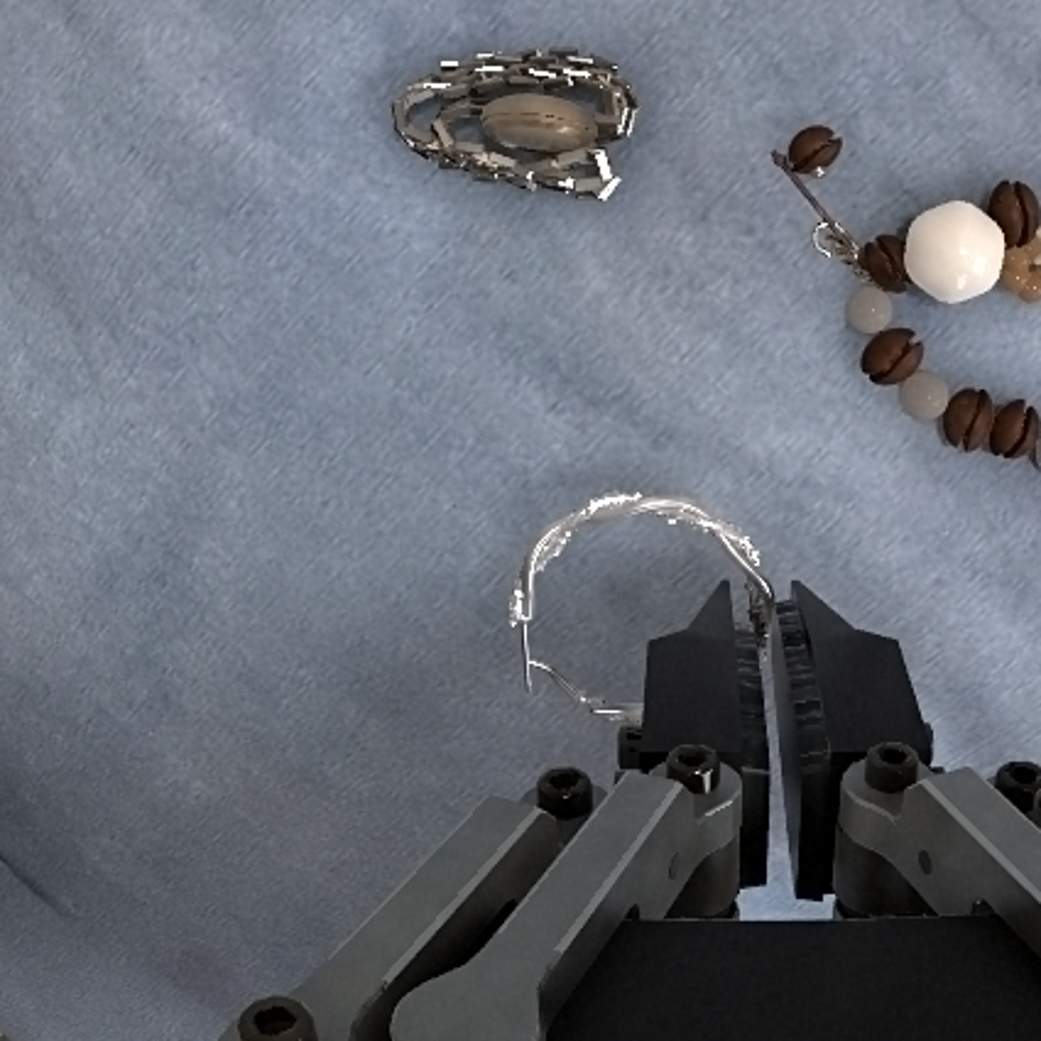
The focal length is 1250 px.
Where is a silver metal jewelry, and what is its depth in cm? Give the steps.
Location: (571, 140)
Opposite edges: (407, 93), (630, 134)
Size in pixels = sqrt((630 - 407)**2 + (134 - 93)**2) = 227 px
Actual size ~ 4.1 cm
Distance from the camera = focal length * actual size / size in pixels = 1250 * 4.1 / 227 = 22.6 cm
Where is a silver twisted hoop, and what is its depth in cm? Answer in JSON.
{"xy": [620, 711], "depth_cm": 18.9}
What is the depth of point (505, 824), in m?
0.102
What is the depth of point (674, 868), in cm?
10.9
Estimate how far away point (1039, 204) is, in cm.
21.4
